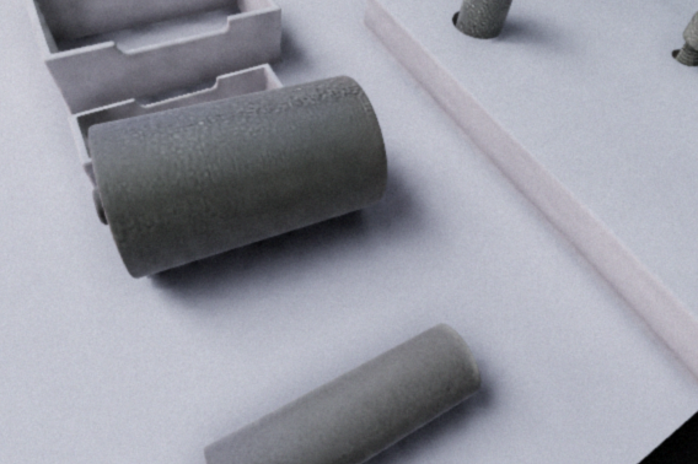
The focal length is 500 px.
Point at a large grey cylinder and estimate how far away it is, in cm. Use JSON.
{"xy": [231, 171], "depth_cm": 9.9}
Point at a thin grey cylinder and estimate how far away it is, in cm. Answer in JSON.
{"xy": [398, 399], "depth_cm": 8.9}
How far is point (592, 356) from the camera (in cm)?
11.4
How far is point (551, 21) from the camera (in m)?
0.176
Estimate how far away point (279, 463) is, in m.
0.081
